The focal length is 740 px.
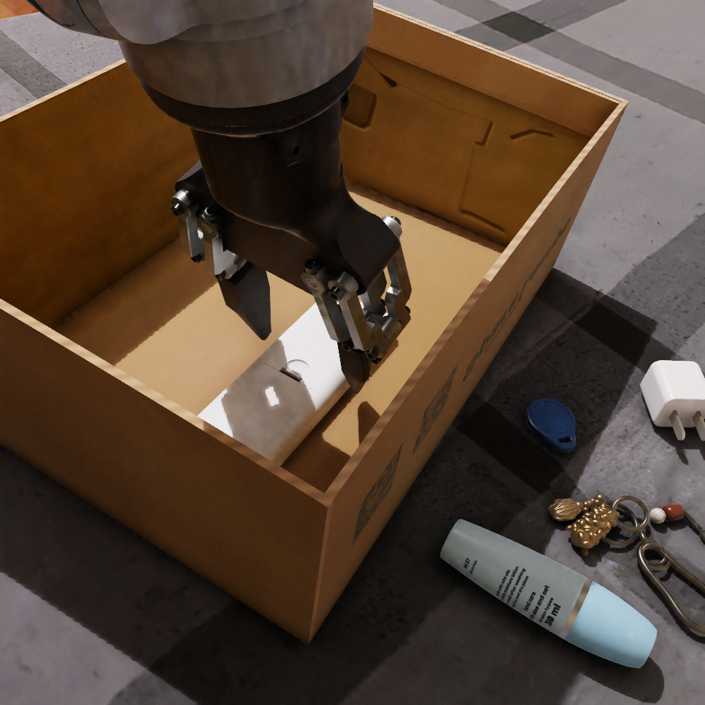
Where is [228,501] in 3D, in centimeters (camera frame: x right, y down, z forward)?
(-4.2, 5.0, 24.8)

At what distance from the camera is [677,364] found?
392mm

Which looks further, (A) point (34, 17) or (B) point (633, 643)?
(A) point (34, 17)

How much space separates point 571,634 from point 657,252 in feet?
0.987

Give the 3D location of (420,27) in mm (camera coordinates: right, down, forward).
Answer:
(39, -189, 429)

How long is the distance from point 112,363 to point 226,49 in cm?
23.7

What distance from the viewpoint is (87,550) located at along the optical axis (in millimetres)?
316

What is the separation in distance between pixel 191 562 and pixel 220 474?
8.9 cm

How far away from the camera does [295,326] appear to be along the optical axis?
0.394 m

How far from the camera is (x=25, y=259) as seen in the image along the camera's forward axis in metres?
0.356

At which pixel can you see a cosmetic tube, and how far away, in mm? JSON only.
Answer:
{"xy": [626, 635], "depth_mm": 286}

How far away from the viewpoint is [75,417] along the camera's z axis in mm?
274

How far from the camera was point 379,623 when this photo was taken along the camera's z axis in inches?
12.02

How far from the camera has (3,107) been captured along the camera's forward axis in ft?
1.814

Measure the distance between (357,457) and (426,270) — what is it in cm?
25.2

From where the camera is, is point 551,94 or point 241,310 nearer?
point 241,310

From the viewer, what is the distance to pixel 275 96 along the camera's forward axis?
195 millimetres

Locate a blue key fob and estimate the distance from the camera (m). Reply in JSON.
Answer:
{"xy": [542, 415], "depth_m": 0.385}

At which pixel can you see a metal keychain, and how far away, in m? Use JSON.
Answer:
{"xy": [587, 524], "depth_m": 0.338}

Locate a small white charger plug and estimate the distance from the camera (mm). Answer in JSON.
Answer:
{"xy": [684, 400], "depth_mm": 377}

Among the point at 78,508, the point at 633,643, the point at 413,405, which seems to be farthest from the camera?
the point at 78,508
